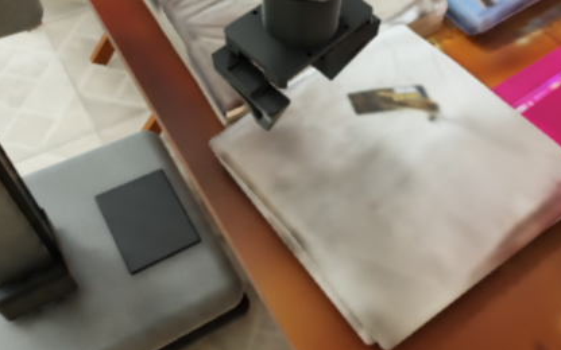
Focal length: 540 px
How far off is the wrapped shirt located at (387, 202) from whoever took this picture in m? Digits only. 0.506
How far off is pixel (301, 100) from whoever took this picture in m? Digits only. 0.564
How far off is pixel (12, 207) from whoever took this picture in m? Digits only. 0.827
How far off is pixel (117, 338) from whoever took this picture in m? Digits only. 1.027
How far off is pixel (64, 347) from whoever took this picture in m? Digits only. 1.013
